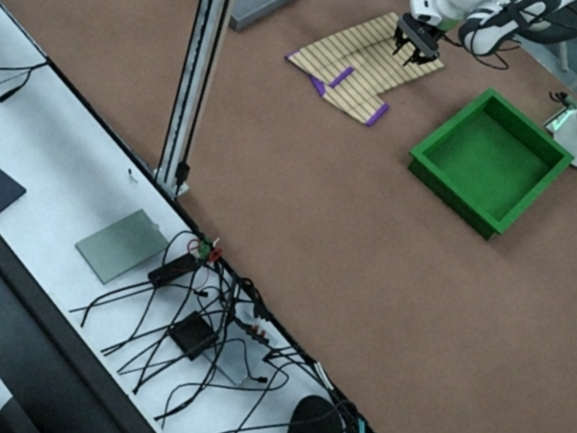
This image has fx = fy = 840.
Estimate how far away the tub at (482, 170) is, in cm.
205.3
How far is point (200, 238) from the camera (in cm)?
177.8
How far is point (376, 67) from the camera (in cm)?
227.1
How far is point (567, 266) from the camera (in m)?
2.02
